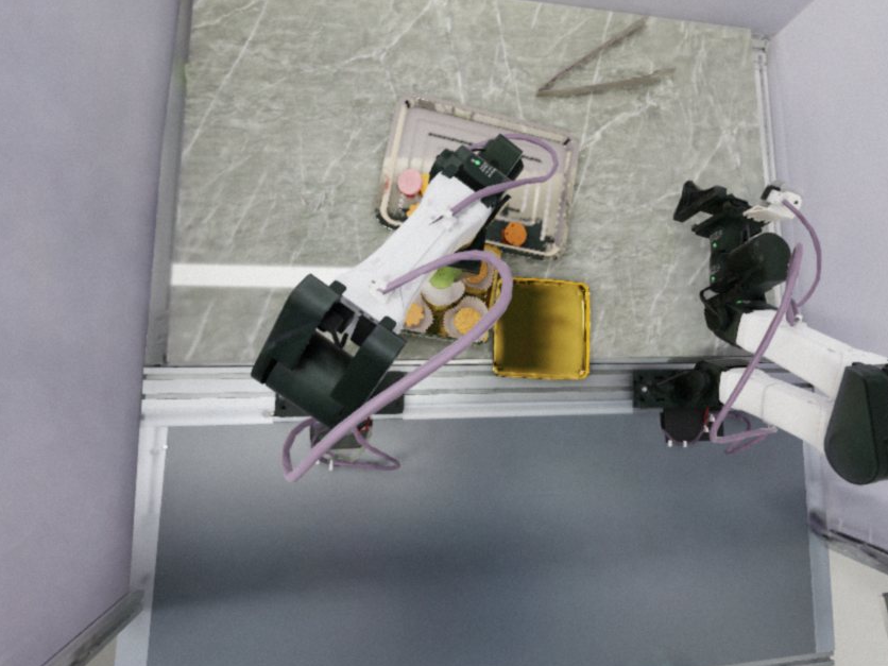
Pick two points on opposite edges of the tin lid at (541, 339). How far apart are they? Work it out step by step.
Real span ≈ 18.2 cm
Endpoints: (540, 379), (543, 278)
Span in pixels = √((543 - 540)² + (379 - 278)²) = 101 px
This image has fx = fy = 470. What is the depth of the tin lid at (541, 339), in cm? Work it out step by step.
Distance = focal length × real span / span in pixels = 470 × 18.2 / 101 = 84.7 cm
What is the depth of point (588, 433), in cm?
84.6
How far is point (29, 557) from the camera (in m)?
0.50
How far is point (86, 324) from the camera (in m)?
0.59
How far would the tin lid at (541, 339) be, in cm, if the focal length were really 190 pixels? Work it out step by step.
Distance = focal length × real span / span in pixels = 190 × 18.2 / 101 = 34.2 cm
